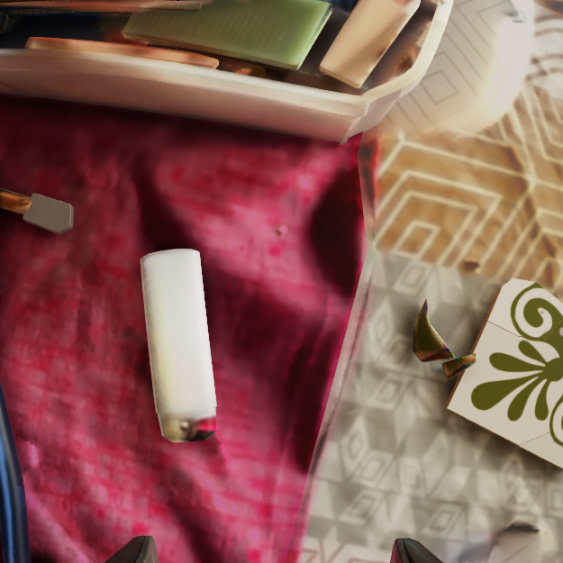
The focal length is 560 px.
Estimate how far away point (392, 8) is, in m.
0.19
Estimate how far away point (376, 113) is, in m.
0.22
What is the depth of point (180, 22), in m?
0.19
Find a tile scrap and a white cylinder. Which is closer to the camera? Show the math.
Tile scrap: at (288, 25), depth ≈ 18.7 cm
White cylinder: at (182, 342), depth ≈ 21.8 cm
Comparison: 18.7 < 21.8
Closer: tile scrap
